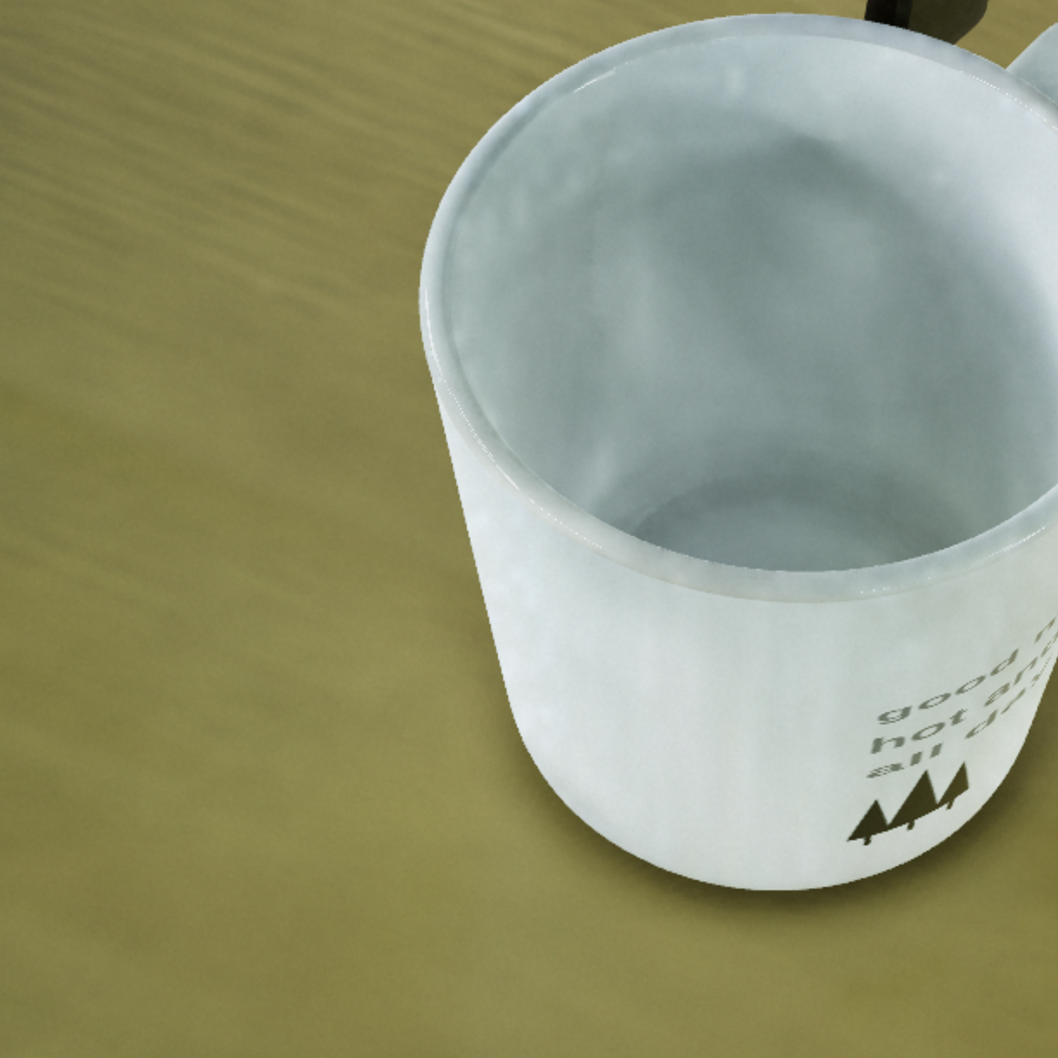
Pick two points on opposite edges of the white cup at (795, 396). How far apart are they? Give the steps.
Physical span ≈ 11.8 cm
Endpoints: (795, 13), (795, 890)
Span in pixels = 890 - 13 = 877 px
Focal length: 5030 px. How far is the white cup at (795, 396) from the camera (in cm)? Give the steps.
Depth = focal length × physical span / span in pixels = 5030 × 11.8 / 877 = 67.7 cm
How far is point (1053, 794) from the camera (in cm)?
70.3
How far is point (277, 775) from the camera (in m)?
0.703
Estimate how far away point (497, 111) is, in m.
0.777
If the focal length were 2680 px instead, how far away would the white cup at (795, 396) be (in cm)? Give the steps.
Depth = focal length × physical span / span in pixels = 2680 × 11.8 / 877 = 36.1 cm
